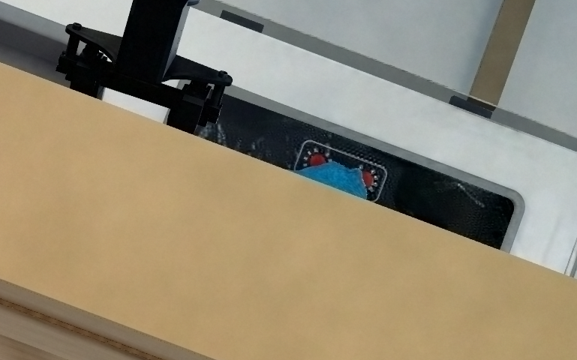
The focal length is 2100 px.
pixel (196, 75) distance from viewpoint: 1.222 metres
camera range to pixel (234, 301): 1.147 metres
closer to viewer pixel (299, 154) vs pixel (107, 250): pixel (107, 250)
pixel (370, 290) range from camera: 1.152 metres
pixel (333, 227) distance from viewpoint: 1.156 metres
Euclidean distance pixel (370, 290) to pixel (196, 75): 0.171 metres
